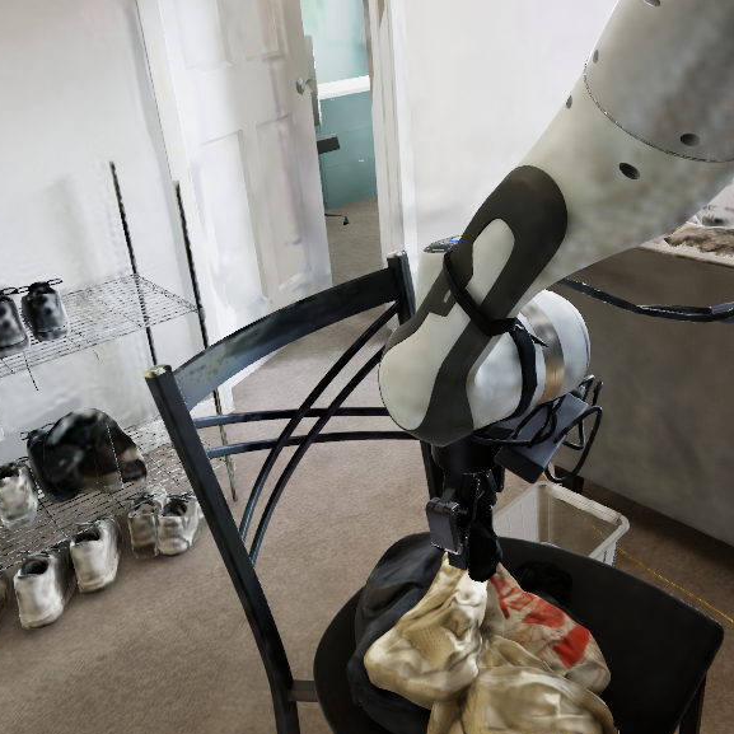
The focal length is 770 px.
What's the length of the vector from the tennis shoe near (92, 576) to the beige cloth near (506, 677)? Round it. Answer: 129 cm
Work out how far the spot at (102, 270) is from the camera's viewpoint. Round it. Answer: 216 cm
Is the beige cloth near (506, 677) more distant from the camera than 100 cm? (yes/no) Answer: no
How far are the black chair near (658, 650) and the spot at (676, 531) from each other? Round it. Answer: 97 cm
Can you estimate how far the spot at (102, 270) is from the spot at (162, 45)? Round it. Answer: 64 cm
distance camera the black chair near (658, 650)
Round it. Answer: 99 cm
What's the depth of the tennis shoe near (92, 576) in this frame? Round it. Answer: 185 cm
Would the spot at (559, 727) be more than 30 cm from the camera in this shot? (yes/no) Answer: yes
